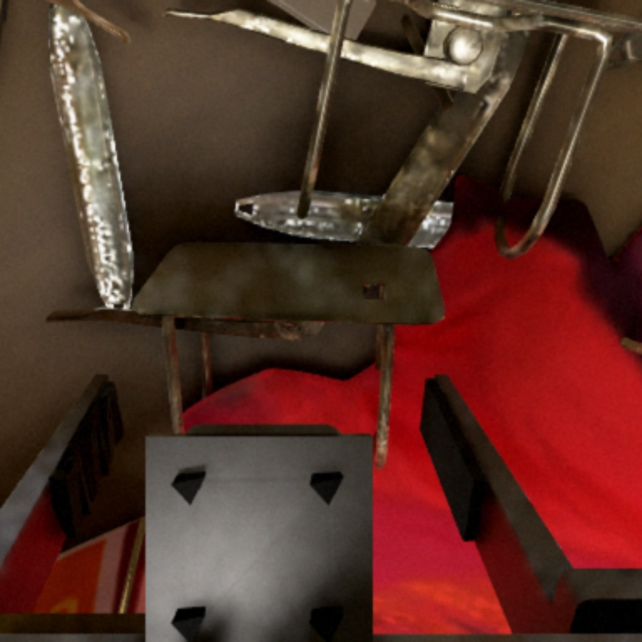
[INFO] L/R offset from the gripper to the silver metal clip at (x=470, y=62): 59 mm right.
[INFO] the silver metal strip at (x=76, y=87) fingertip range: 129 mm.
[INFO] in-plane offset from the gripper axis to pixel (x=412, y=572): 57 mm right, 94 mm down.
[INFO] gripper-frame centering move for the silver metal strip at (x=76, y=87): 69 mm left, 89 mm up.
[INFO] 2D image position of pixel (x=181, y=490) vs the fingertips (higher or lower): Lower.
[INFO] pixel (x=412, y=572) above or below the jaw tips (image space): Below.
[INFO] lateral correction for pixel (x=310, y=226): Right.
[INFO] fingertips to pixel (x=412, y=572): 112 mm.
